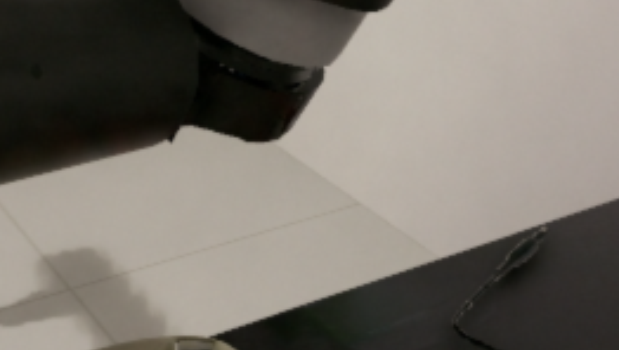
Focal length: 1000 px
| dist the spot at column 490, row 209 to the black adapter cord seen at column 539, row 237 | 1.42 m |
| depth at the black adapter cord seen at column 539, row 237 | 0.59 m |
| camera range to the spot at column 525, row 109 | 1.86 m |
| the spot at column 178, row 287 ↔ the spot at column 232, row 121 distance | 1.72 m |
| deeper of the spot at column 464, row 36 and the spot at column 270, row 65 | the spot at column 464, row 36 |
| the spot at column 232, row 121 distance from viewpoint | 0.29 m |
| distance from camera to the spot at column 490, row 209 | 1.99 m |
